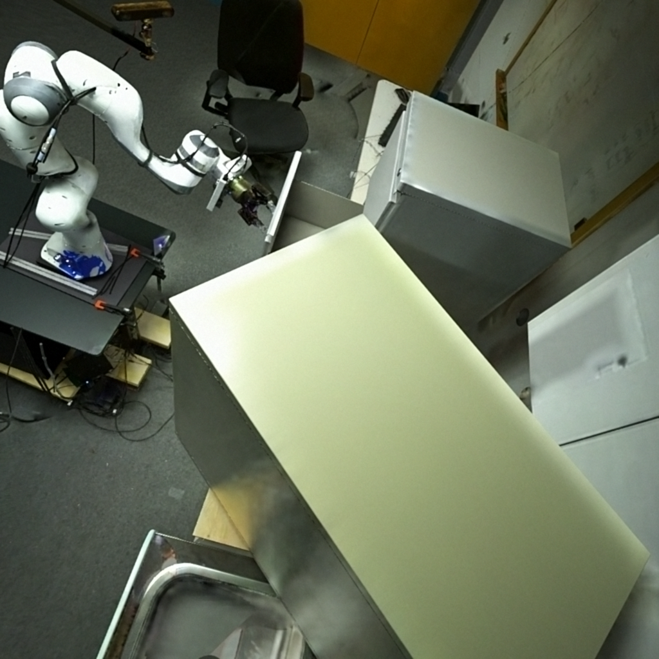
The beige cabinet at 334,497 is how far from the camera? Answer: about 540 mm
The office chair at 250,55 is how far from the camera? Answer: about 2509 mm
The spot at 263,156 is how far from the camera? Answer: about 2957 mm
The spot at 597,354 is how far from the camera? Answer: about 935 mm
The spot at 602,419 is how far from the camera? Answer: about 870 mm
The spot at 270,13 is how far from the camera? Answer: about 2378 mm
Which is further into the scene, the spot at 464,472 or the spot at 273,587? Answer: the spot at 273,587
